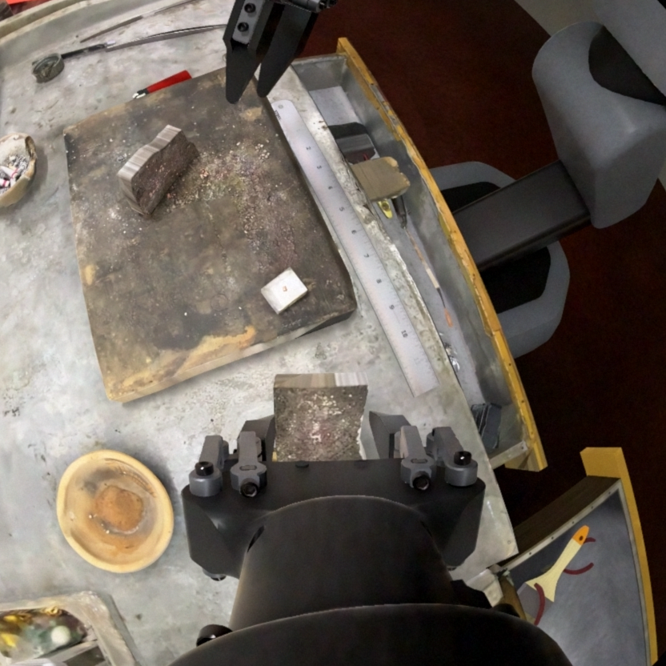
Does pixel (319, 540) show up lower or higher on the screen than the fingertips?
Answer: lower
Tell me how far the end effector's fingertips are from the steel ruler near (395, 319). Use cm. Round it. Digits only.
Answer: 15
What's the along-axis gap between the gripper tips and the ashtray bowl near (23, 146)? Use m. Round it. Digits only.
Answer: 0.14
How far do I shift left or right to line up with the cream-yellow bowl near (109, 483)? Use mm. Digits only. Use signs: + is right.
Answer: -169
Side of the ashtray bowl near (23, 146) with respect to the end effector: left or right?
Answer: left
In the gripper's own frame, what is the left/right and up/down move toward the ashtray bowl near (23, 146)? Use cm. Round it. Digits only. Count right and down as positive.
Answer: (-32, -24)
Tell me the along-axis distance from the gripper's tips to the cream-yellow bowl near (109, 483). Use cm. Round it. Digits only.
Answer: 6
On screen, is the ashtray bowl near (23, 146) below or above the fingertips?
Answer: above
